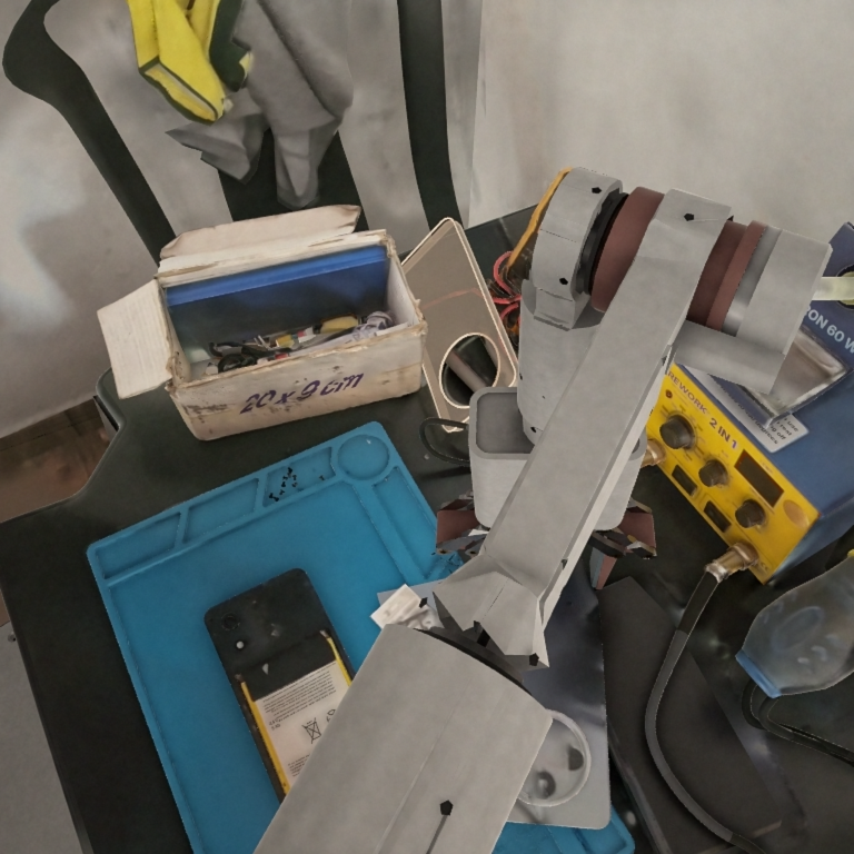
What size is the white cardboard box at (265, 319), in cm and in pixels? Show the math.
Physical size ≈ 23.2 cm
Opposite edges: (109, 356), (410, 286)
Size in pixels = √((410 - 109)² + (356 - 286)²) = 309 px
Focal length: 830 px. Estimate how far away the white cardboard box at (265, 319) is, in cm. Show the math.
Distance from the camera = focal length · physical size / size in pixels = 830 · 23.2 / 309 = 62.3 cm
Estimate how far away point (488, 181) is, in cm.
143.3
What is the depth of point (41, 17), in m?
0.74
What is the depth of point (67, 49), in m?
1.02
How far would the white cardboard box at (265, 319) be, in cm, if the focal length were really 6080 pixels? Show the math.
Distance from the camera = focal length · physical size / size in pixels = 6080 · 23.2 / 309 = 456.5 cm
